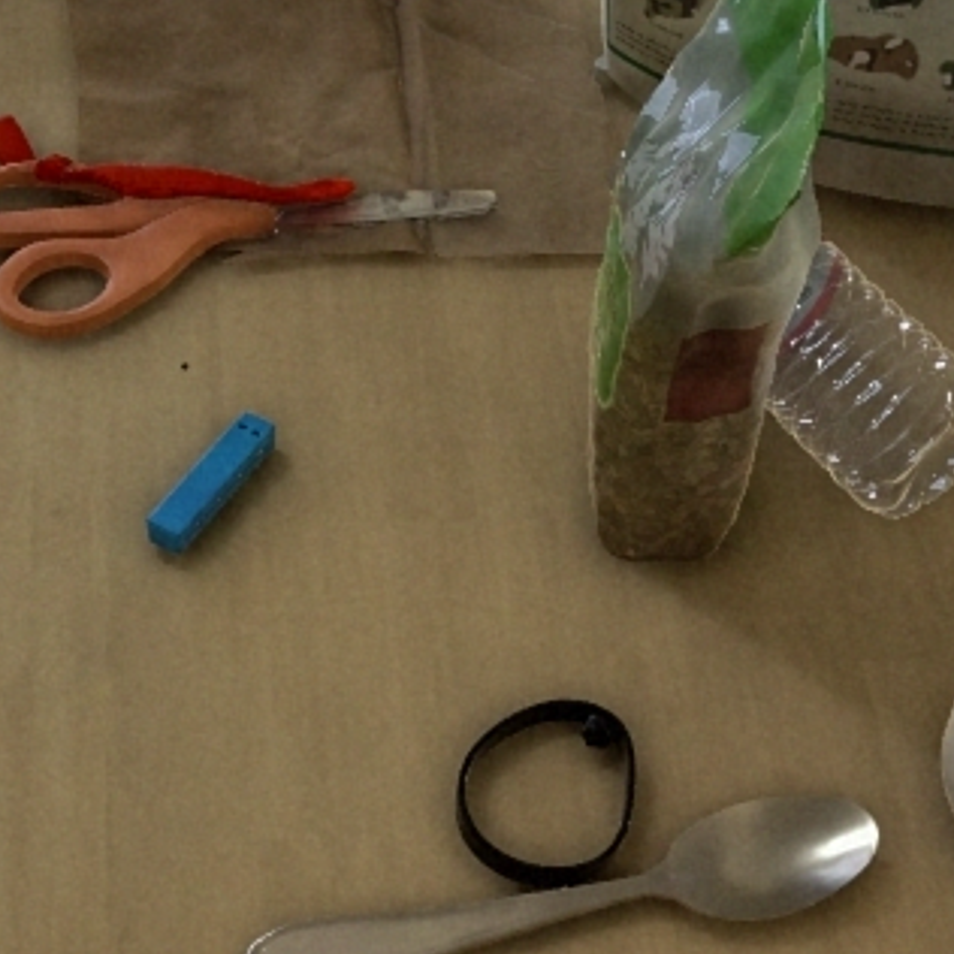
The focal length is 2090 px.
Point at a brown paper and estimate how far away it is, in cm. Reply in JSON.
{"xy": [396, 110], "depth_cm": 83.2}
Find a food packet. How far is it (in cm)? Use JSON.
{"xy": [665, 363], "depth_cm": 64.0}
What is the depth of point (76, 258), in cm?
74.7
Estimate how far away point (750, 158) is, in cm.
59.2
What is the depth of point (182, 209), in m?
0.764
